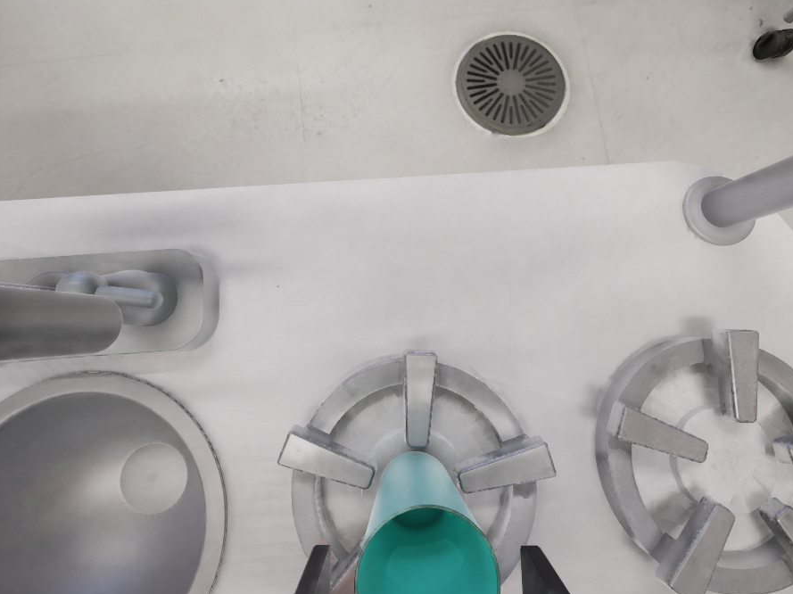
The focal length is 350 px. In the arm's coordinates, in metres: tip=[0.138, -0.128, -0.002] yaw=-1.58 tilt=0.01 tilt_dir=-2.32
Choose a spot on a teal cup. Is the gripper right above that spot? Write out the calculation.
Teal cup: at (425, 574)
Going straight down, the gripper lands at: (417, 498)
Offset right in the picture ≈ 0.001 m
Offset up in the picture ≈ -0.017 m
Picture right, in the arm's axes = (cos(yaw), sin(yaw)) = (cos(-1.58), sin(-1.58)) = (-0.009, -1.000)
Picture up, in the arm's axes = (-sin(yaw), cos(yaw)) = (1.000, -0.009)
Move = offset right × picture right + offset up × picture up = 0.001 × (-0.009, -1.000) + (-0.017) × (1.000, -0.009) = (-0.017, -0.001) m
Goal = tip + move = (0.138, -0.128) + (-0.017, -0.001) = (0.121, -0.129) m
Distance to move = √((-0.017)² + (-0.001)²) = 0.017 m
Lined up (within 0.02 m)? 0.017 < 0.02, so yes
